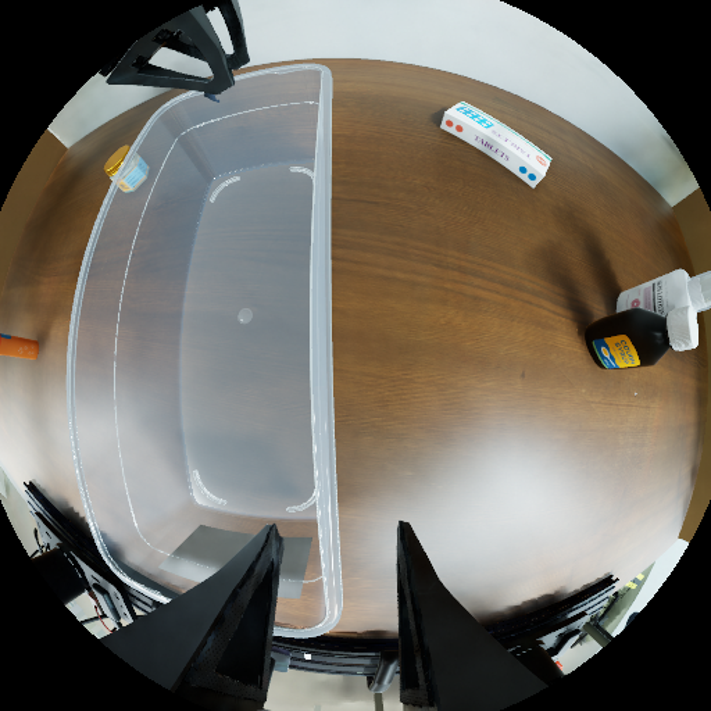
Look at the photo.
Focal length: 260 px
Is the clear plastic container @ (159, 431) nearer to the camera than the point at (402, 77), or the other way round?
A: the clear plastic container @ (159, 431) B: the point at (402, 77)
A: the clear plastic container @ (159, 431)
How far is the point at (353, 553) from me, looking through this camera?
A: 5.8 cm B: 9.6 cm C: 26.6 cm D: 16.0 cm
D: 16.0 cm
What's the distance to the dark bottle @ (629, 331) from the camera position?
A: 19.0 cm B: 5.2 cm C: 12.4 cm D: 8.0 cm
C: 12.4 cm
The clear plastic container @ (159, 431) is how far from the dark bottle @ (629, 331)?
A: 63.8 cm B: 35.1 cm
B: 35.1 cm
what is distance of the point at (563, 433) to the camera
A: 9.8 cm B: 17.1 cm
B: 17.1 cm
Give me the depth of the point at (604, 418).
A: 11.6 cm B: 17.2 cm
B: 17.2 cm
From this vantage point, how far off is the point at (356, 433)?
A: 17.0 cm B: 8.3 cm C: 4.1 cm D: 34.8 cm
A: 17.0 cm
Distance from the point at (604, 418) to the point at (563, 433)?
A: 4.5 cm B: 6.7 cm C: 3.0 cm D: 10.1 cm
B: 6.7 cm
